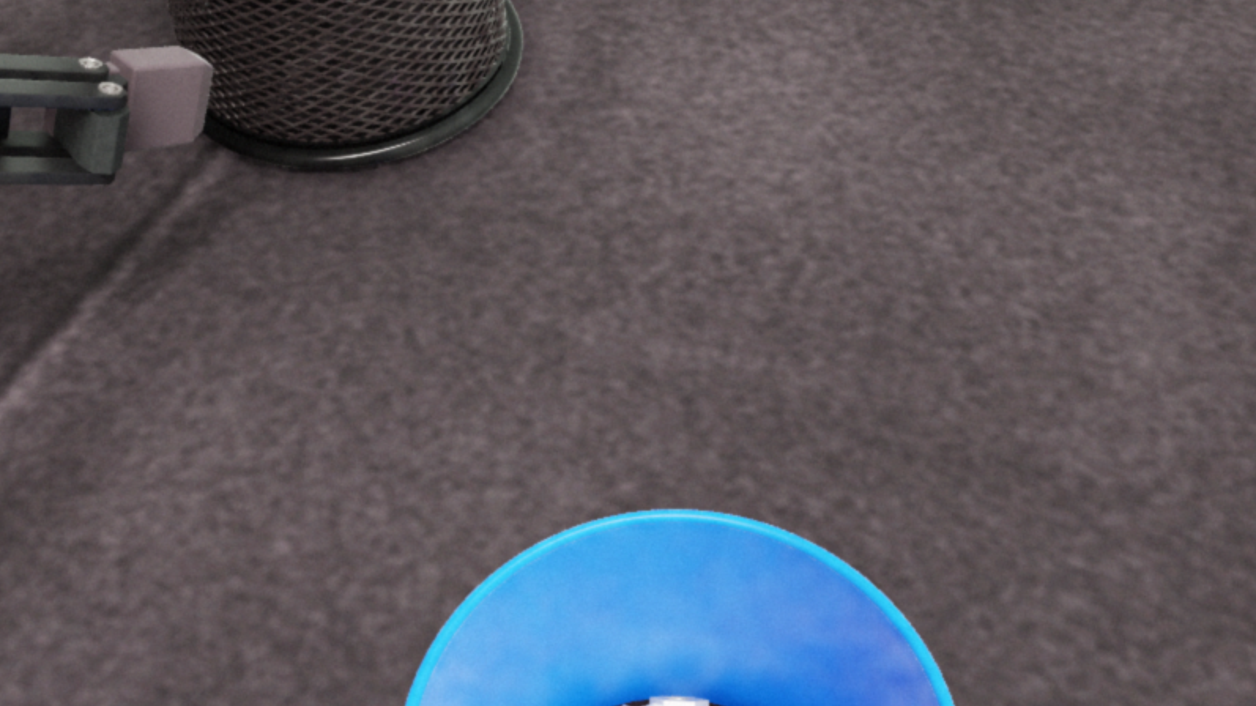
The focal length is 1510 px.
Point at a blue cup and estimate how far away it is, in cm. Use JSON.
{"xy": [605, 610], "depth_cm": 19.0}
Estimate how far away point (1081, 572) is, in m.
0.276
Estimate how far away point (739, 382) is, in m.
0.309
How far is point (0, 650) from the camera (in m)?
0.269
